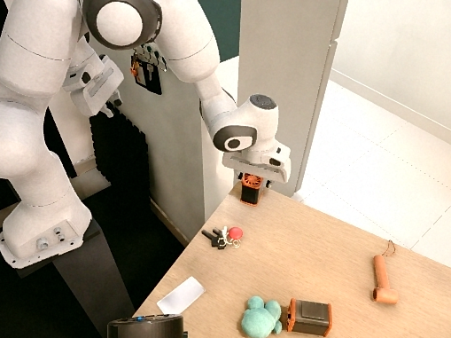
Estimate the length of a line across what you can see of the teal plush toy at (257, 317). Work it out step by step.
Real size ≈ 9.2 cm
Edges: (243, 314), (281, 323)
Size in pixels = √((281 − 243)² + (323 − 314)²) = 39 px
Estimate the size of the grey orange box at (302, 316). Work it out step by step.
Real size ≈ 10.0 cm
Edges: (287, 314), (332, 320)
Size in pixels = √((332 − 287)² + (320 − 314)²) = 45 px
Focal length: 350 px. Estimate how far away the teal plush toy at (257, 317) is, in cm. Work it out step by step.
Distance = focal length × real size ÷ size in pixels = 350 × 9.2 ÷ 39 = 82.6 cm
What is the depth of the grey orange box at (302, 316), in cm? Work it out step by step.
Distance = focal length × real size ÷ size in pixels = 350 × 10.0 ÷ 45 = 77.8 cm
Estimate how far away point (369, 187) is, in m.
2.213
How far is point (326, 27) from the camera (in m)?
1.342
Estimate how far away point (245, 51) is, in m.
1.121
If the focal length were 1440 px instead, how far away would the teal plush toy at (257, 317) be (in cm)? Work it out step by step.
Distance = focal length × real size ÷ size in pixels = 1440 × 9.2 ÷ 39 = 339.7 cm
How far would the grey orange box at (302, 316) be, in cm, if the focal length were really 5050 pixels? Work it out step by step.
Distance = focal length × real size ÷ size in pixels = 5050 × 10.0 ÷ 45 = 1122.2 cm
